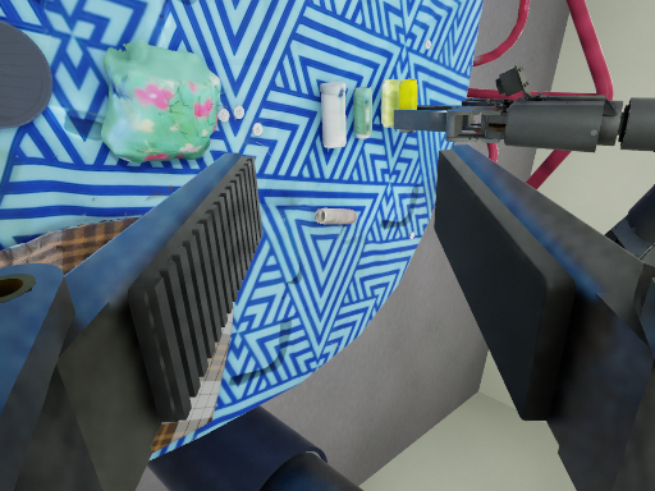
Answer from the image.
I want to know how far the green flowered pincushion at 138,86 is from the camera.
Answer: 32.0 centimetres
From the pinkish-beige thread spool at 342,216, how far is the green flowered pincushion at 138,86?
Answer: 28.2 centimetres
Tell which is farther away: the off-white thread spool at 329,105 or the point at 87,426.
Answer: the off-white thread spool at 329,105
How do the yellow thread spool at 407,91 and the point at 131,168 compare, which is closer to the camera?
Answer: the point at 131,168
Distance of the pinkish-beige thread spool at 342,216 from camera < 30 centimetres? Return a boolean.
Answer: false
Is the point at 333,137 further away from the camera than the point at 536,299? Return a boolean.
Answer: true
